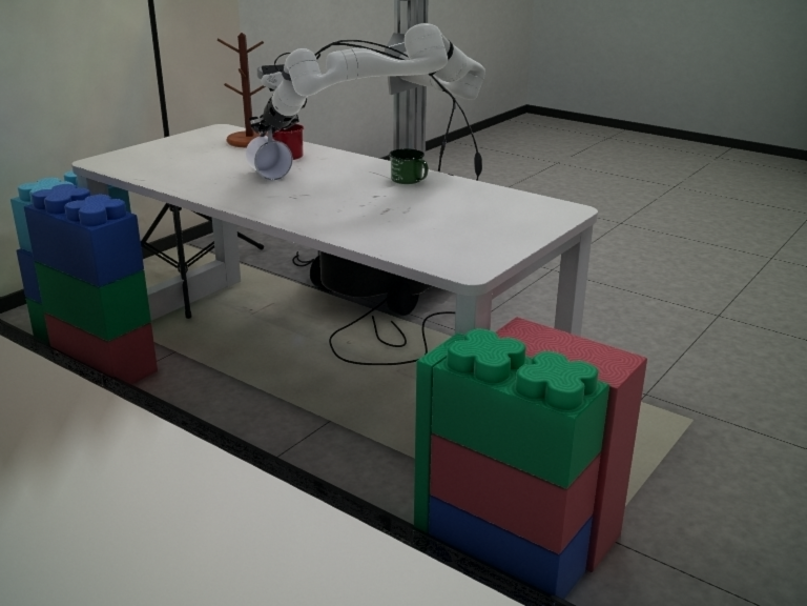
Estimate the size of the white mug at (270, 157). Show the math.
Real span ≈ 13.2 cm
Opposite edges: (253, 139), (286, 174)
Span in the image = sqrt((286 - 253)^2 + (174 - 139)^2) = 48 px
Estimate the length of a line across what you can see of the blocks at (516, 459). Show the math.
Real span ≈ 50.9 cm
Opposite edges: (500, 569), (537, 323)
Span in the image = sqrt((537 - 500)^2 + (569 - 323)^2) = 249 px
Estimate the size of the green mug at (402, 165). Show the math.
Real span ≈ 10.3 cm
Opposite edges: (390, 167), (427, 164)
Span in the image = sqrt((427 - 390)^2 + (167 - 164)^2) = 37 px
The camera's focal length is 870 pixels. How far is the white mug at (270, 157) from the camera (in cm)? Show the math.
Distance from the camera = focal length * real span / span in the image = 870 * 13.2 / 48 = 239.2 cm
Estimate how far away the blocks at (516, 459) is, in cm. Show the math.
Distance from the camera = focal length * real span / span in the image = 870 * 50.9 / 249 = 177.8 cm
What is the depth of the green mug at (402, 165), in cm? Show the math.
Distance from the camera = focal length * real span / span in the image = 870 * 10.3 / 37 = 242.2 cm
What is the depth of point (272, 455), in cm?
210.3
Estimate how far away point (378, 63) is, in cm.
203.6
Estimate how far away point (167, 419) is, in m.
2.33
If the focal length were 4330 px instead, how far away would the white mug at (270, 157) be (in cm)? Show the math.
Distance from the camera = focal length * real span / span in the image = 4330 * 13.2 / 48 = 1190.8 cm
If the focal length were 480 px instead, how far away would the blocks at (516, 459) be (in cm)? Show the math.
Distance from the camera = focal length * real span / span in the image = 480 * 50.9 / 249 = 98.1 cm
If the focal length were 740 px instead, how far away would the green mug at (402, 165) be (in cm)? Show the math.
Distance from the camera = focal length * real span / span in the image = 740 * 10.3 / 37 = 206.0 cm
